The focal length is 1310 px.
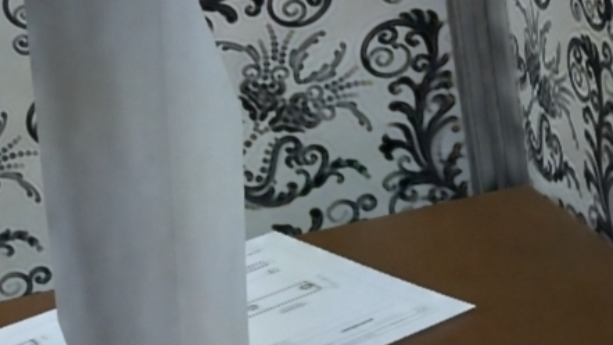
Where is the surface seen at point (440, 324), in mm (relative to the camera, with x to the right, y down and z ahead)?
(71, 81, 695)

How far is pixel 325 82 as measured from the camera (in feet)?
3.046

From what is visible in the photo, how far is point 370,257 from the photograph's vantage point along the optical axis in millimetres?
809

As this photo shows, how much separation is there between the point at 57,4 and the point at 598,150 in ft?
1.588

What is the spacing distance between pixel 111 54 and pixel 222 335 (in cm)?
12.5

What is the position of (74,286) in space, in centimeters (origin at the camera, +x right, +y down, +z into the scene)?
(-7.6, 3.7, 42.7)

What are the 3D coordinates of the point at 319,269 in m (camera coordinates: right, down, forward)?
(0.008, 0.059, 0.795)

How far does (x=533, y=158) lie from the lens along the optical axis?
3.026ft

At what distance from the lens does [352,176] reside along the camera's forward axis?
0.950m

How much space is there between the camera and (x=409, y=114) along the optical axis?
3.104ft

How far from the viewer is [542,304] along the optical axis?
700mm

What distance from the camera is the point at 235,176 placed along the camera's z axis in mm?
154

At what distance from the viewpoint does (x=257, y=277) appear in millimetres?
799

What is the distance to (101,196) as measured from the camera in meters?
0.342
